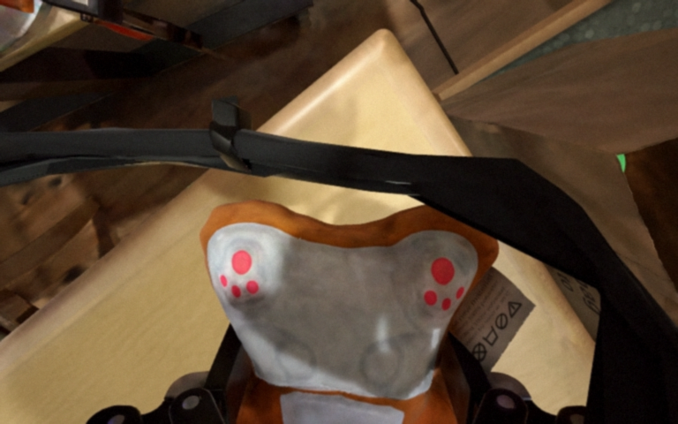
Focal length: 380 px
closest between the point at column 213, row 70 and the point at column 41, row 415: The point at column 41, row 415
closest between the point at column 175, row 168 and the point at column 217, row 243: The point at column 217, row 243
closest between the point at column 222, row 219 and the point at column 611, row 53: The point at column 222, row 219
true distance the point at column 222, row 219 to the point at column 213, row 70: 95 cm
